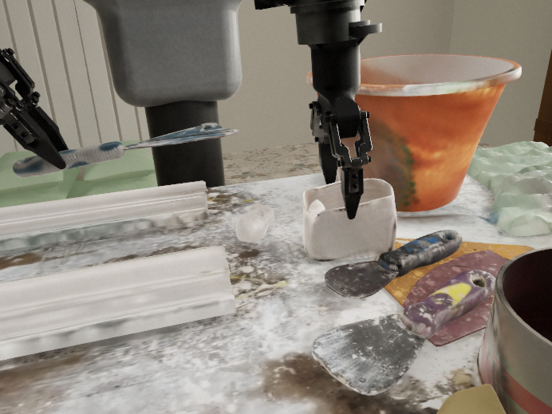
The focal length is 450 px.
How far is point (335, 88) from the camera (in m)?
0.446
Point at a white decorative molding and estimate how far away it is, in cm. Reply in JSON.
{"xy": [12, 220], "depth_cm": 60.1}
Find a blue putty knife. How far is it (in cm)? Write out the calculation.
Position in the image: (88, 156)
Edge pixels: (12, 170), (223, 128)
Apparent size = sqrt((223 - 12)^2 + (170 - 128)^2) = 215 px
Physical size: about 20.8 cm
Depth = focal length * physical size / apparent size = 450 * 20.8 / 215 = 43.5 cm
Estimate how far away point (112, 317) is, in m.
0.406
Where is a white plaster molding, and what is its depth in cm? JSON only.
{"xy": [167, 283], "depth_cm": 43.8}
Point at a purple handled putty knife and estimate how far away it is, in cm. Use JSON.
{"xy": [389, 356], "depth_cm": 36.2}
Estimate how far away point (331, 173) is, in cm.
55.5
